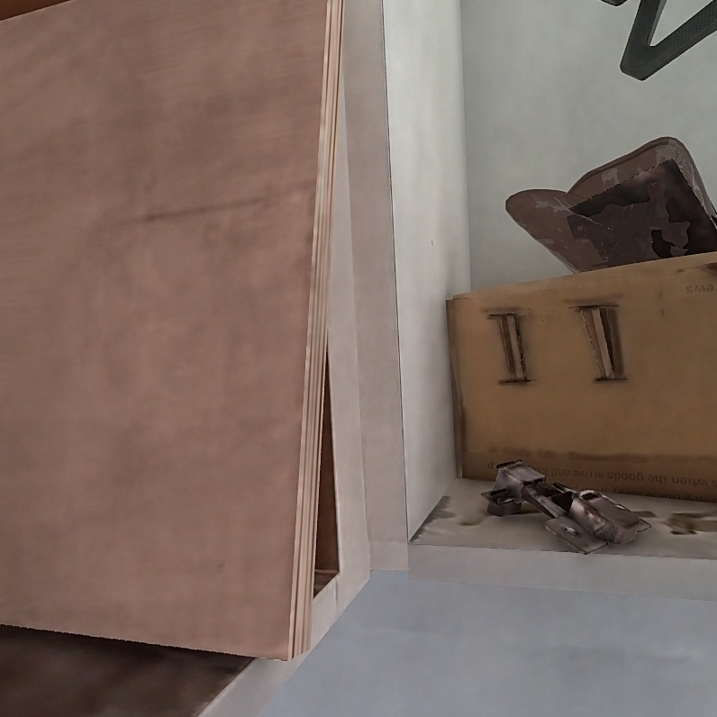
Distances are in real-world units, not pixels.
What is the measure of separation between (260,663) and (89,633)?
6.1 cm

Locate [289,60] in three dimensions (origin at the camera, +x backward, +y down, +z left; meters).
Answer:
(-0.229, -0.114, 0.026)

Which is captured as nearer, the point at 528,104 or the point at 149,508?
the point at 149,508

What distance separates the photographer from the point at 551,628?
542mm

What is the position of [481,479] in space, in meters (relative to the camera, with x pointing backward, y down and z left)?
(-0.426, 0.091, -0.092)

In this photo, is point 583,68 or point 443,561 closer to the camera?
point 443,561

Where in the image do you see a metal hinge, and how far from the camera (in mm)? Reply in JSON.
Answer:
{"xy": [593, 512], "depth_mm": 275}

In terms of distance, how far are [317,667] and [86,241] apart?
0.550 meters

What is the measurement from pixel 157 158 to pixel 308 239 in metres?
0.081

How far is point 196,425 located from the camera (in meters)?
0.203

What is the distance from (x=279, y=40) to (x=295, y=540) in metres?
0.189

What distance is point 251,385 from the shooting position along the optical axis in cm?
19.9

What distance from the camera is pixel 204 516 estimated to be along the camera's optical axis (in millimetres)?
193

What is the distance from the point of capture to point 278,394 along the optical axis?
19.5 cm

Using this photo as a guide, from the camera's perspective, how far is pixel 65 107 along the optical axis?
0.265m

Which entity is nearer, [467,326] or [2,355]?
[2,355]

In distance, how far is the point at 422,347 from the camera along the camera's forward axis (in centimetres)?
34.4

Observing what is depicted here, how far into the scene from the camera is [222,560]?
0.187 metres
